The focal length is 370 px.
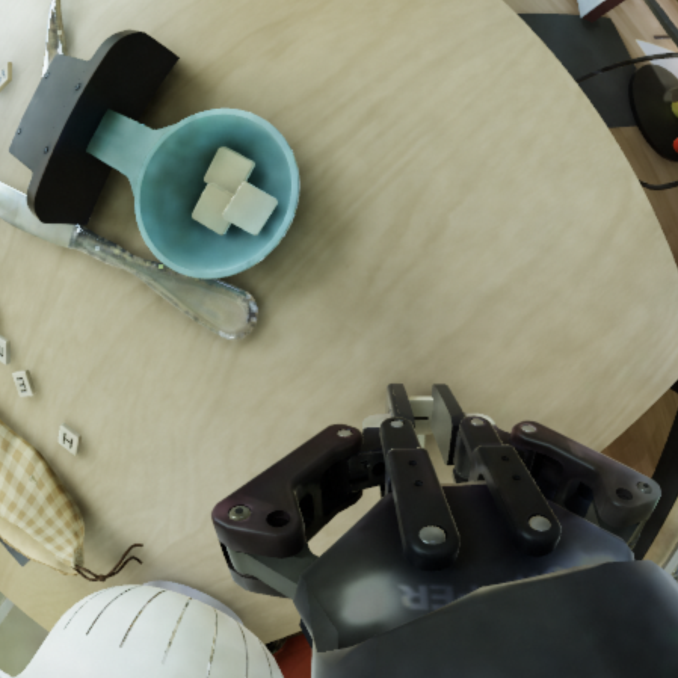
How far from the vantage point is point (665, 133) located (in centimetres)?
69.3

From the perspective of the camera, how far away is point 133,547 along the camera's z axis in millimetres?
231

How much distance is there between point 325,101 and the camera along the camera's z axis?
151 mm

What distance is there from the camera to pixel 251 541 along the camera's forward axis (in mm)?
75

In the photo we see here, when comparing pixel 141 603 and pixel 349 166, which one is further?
pixel 141 603

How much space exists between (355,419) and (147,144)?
16.9cm

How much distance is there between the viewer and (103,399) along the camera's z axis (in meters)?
0.198

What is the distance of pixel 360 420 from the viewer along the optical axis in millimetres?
194

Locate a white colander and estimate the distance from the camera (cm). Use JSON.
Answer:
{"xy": [100, 669], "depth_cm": 11.7}

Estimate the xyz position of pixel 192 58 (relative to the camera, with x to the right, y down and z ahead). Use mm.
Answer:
(-78, -149, 144)

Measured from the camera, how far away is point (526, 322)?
0.574 ft

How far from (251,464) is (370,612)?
0.536 ft

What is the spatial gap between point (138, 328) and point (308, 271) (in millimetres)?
101

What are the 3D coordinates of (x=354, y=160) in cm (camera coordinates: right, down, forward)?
(0.6, -8.4, 15.8)

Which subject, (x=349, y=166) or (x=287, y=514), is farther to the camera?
(x=349, y=166)

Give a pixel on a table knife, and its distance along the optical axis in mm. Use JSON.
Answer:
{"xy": [216, 296], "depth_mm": 172}

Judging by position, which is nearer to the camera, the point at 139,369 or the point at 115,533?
the point at 139,369

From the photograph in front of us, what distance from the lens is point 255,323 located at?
0.596 feet

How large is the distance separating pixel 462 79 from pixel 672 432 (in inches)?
14.77
